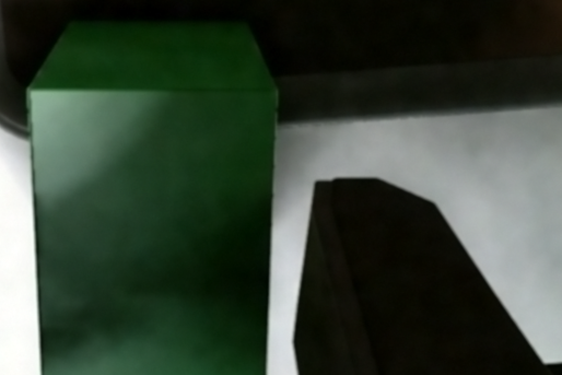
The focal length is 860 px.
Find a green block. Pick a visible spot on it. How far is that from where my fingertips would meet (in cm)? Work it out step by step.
Where the fingertips would meet: at (115, 243), depth ≈ 9.6 cm
Green block: at (145, 115), depth ≈ 8.8 cm
Forward = object depth − fingertip depth = 8.8 − 9.6 = -0.8 cm
Right of the fingertips ≈ 0.4 cm
Down from the fingertips ≈ -1.4 cm
Straight-line distance = √(forward² + right² + down²) = √((-0.8)² + 0.4² + (-1.4)²) = 1.7 cm
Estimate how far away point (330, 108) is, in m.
0.127
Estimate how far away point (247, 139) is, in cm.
8.9
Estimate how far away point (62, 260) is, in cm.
9.3
